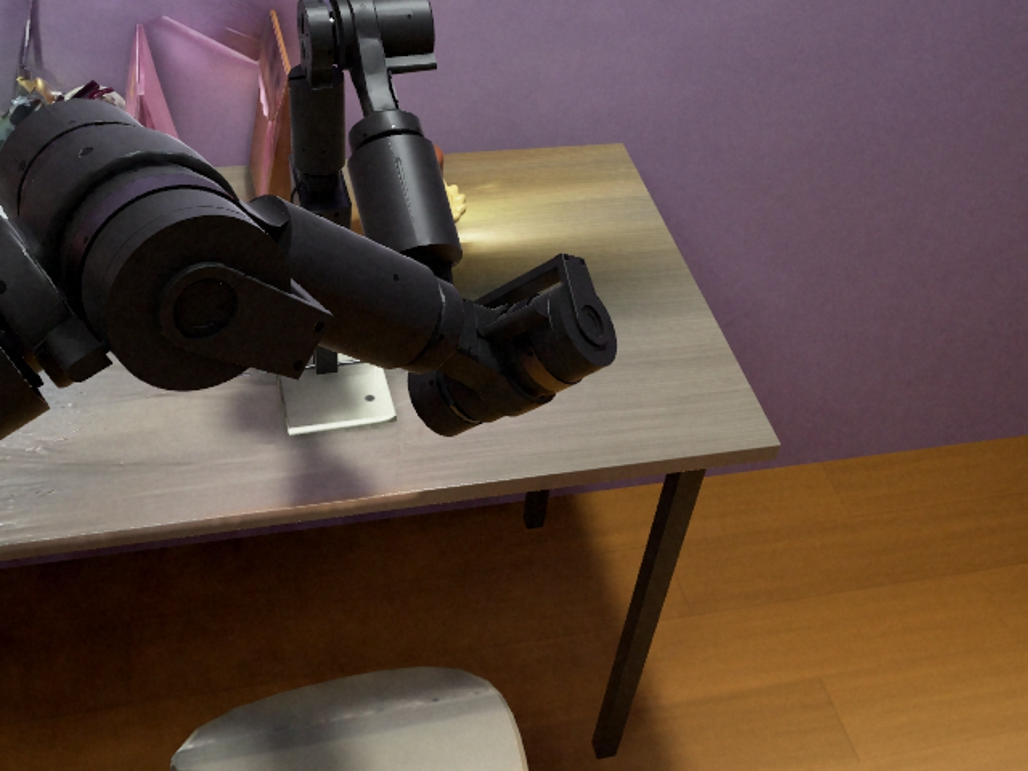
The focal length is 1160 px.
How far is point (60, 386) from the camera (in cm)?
53.4
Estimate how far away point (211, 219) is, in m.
0.484
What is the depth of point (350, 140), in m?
0.915
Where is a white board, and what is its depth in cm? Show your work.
Position in the image: (346, 399)
Edge pixels: (282, 404), (390, 390)
Size in the image = √((390 - 282)² + (404 - 390)²) = 109 px
True size ≈ 10.9 cm
Distance from the camera = focal length · true size / size in the image = 1160 · 10.9 / 109 = 116.0 cm
